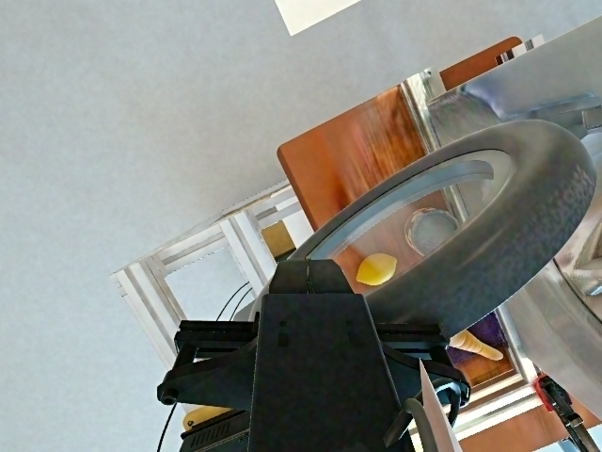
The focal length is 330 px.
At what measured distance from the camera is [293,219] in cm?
48.9

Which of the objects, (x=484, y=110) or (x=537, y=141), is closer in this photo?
(x=537, y=141)

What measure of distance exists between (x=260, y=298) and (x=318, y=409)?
0.213 meters

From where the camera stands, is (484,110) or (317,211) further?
(317,211)

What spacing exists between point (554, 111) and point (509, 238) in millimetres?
192

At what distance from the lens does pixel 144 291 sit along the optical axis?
44.5 centimetres

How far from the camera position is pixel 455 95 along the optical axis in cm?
33.2

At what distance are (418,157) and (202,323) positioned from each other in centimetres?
40.5

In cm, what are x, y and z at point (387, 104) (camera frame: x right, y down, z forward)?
(11.4, -16.0, 44.4)

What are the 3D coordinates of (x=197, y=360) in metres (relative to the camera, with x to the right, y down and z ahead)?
(-0.145, 0.187, 0.466)

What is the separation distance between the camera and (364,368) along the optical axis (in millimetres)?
68

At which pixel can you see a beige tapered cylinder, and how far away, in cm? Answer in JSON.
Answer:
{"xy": [473, 343], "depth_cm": 46.5}

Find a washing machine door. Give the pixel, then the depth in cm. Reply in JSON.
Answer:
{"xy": [469, 219], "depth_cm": 16.6}

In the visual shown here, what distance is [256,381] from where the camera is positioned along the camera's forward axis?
6.6 centimetres

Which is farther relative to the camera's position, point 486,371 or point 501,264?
point 486,371

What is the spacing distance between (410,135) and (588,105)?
234 millimetres

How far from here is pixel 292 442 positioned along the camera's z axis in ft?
0.183

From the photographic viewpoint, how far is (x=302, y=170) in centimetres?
45.8

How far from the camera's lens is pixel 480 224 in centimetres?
13.7
